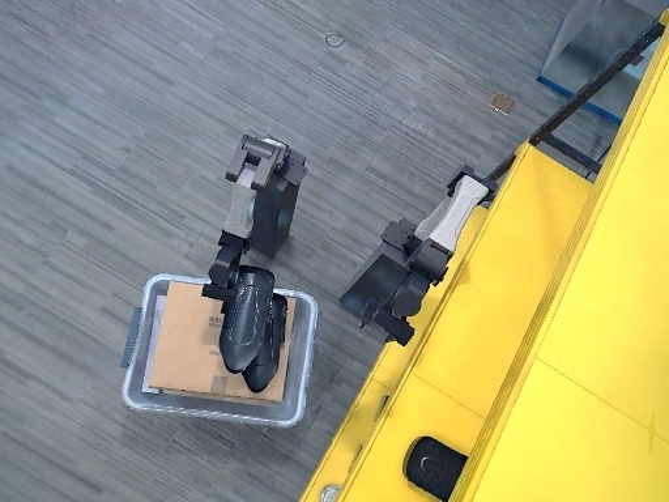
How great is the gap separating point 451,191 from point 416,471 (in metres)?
0.809

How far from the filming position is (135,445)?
205.2 cm

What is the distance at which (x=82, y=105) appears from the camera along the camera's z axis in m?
2.407

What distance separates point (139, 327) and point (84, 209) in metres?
0.885

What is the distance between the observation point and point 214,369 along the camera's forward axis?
63.60 inches

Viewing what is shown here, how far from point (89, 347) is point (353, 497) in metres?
1.325

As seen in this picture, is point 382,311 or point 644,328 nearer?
point 644,328

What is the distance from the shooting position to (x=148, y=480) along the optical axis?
6.645ft

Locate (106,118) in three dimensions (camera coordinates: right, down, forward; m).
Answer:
(-1.086, -0.631, 2.408)

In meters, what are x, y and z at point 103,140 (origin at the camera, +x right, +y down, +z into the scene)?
(-1.084, -0.519, 2.376)

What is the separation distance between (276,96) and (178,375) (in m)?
1.552

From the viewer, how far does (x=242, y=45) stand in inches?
103.49

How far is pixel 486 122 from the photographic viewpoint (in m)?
2.732

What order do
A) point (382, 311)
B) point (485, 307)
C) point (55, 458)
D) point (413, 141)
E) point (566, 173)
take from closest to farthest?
point (382, 311), point (485, 307), point (566, 173), point (55, 458), point (413, 141)

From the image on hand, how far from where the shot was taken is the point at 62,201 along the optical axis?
2.270 metres

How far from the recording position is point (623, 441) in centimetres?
84.0

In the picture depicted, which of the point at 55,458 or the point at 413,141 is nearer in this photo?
the point at 55,458
